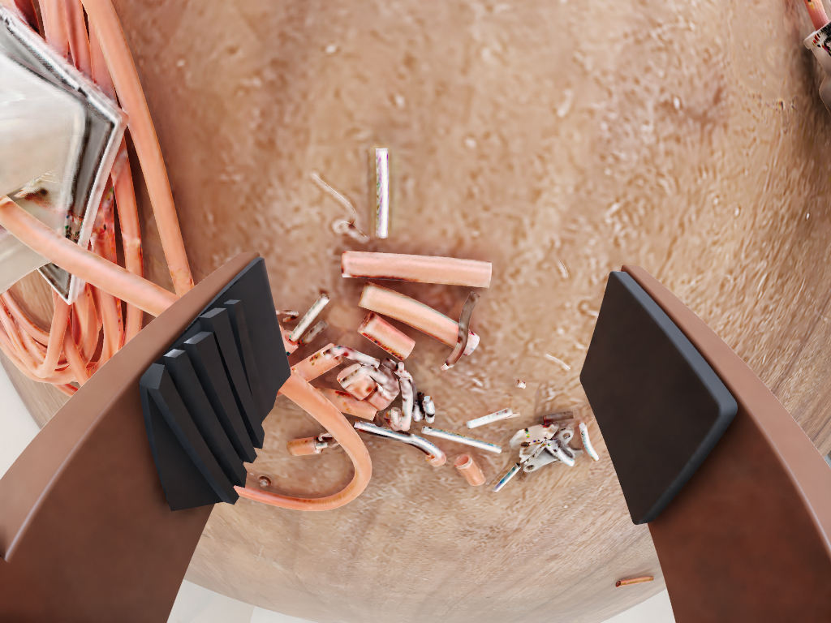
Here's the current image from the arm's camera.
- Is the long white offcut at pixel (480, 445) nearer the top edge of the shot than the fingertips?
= no
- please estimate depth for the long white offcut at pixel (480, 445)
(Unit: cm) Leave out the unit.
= 14.5
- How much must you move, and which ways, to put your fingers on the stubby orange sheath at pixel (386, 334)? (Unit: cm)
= left 1.6; down 2.9; forward 3.8
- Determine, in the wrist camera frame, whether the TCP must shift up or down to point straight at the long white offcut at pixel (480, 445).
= down
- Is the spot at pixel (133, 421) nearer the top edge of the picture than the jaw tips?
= no
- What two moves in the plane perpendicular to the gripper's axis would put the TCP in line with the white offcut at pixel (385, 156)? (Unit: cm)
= left 1.5; up 2.5
